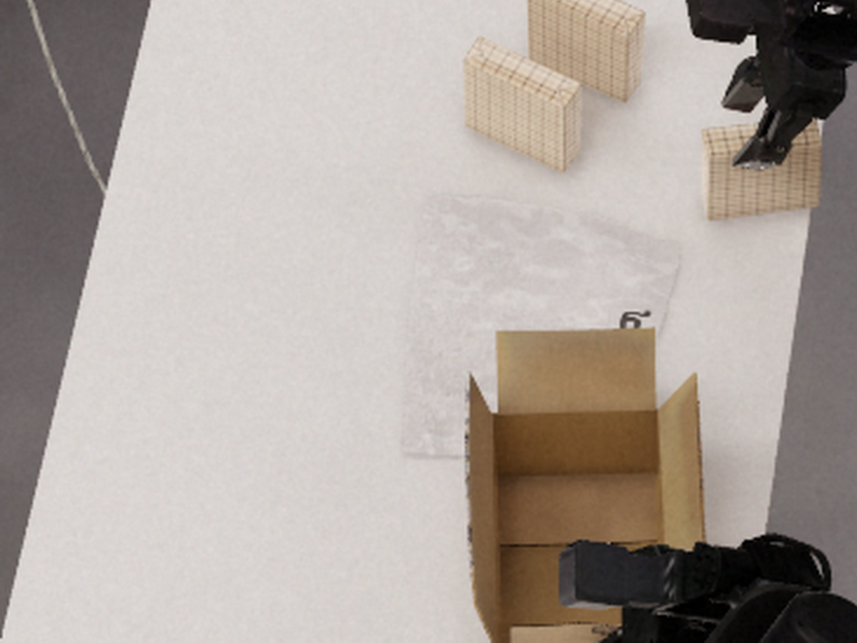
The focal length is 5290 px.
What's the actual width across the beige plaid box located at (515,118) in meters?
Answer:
0.11 meters.
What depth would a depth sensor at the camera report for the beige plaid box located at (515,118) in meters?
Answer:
4.56 meters.
